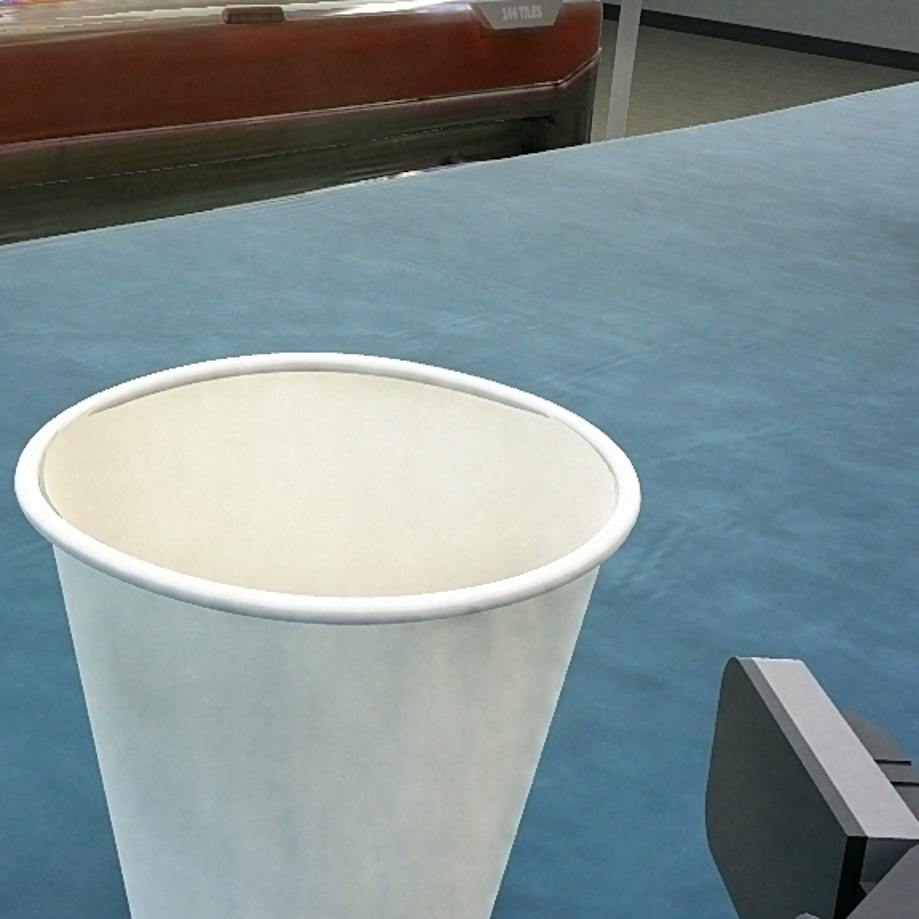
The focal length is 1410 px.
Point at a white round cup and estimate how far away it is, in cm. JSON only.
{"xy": [364, 758], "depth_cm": 15.4}
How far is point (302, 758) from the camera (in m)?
0.154
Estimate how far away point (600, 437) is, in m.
0.184
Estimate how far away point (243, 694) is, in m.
0.150
